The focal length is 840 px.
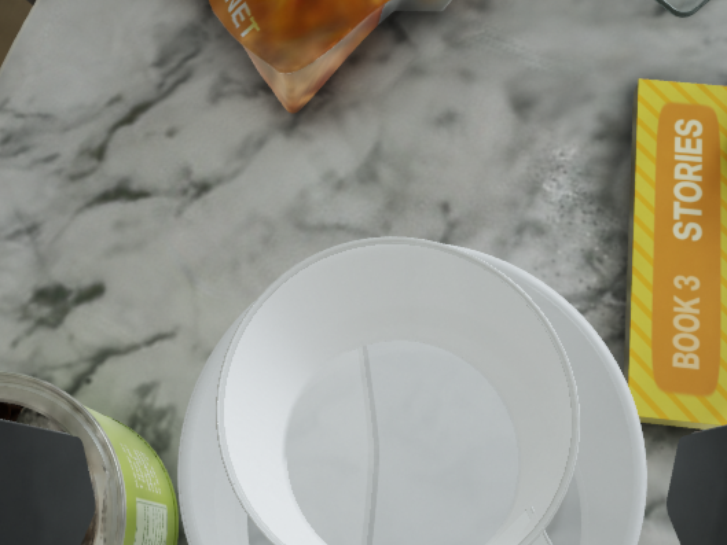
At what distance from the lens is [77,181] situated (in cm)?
33.0

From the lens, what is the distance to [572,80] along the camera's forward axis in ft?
1.088

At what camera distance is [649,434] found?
0.284 metres

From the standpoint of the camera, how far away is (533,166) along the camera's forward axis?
12.60 inches

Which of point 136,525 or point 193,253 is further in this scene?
point 193,253

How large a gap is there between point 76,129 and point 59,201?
3.1 centimetres

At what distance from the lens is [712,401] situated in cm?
27.6

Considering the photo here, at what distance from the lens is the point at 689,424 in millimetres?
279

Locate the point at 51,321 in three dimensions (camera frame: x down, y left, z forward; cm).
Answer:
(1.8, 11.3, 31.1)

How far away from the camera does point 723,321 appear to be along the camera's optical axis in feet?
0.934

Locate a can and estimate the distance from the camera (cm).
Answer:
[155,536], 26.0 cm

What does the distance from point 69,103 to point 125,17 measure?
4.4 centimetres

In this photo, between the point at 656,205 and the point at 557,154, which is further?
the point at 557,154

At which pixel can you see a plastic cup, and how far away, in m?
(430, 503), 0.149 m

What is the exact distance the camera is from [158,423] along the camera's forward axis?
0.971ft

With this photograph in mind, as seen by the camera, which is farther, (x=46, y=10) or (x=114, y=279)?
(x=46, y=10)

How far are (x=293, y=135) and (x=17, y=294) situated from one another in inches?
4.67

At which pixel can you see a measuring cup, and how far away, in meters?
(304, 446), 0.154 meters

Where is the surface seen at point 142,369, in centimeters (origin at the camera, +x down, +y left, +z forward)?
(3.5, 7.9, 30.3)
